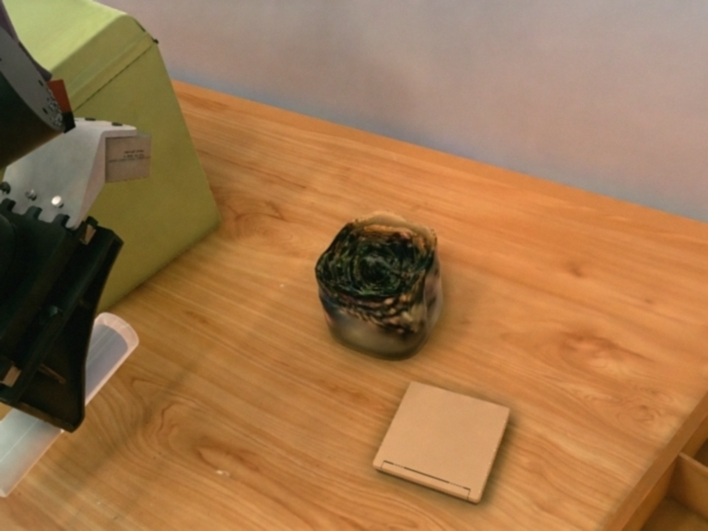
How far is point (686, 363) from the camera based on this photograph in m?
0.47

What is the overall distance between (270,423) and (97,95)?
10.04 inches

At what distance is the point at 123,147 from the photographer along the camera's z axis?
0.39 metres

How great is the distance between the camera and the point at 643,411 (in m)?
0.45

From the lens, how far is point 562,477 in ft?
1.40

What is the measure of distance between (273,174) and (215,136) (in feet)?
0.33

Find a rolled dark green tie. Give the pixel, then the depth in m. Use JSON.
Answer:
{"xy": [385, 306], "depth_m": 0.462}

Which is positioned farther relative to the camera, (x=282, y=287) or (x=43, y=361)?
(x=282, y=287)

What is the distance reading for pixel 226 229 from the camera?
63.3 centimetres

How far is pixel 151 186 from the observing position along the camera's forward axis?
0.57m

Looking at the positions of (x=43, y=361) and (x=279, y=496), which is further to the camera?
(x=279, y=496)

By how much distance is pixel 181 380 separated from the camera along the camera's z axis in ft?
1.71

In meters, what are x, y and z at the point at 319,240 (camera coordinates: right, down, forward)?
(-0.029, -0.021, 0.605)

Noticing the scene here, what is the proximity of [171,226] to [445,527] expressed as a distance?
329mm

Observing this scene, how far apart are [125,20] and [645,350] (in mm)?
415

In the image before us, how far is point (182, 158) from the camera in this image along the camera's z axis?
576mm

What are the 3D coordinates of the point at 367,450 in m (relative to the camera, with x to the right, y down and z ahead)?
(0.008, 0.117, 0.457)

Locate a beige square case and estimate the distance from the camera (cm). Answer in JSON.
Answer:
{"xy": [442, 455], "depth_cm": 43.4}

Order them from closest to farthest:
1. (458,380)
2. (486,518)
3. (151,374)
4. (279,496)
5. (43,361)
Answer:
1. (43,361)
2. (486,518)
3. (279,496)
4. (458,380)
5. (151,374)
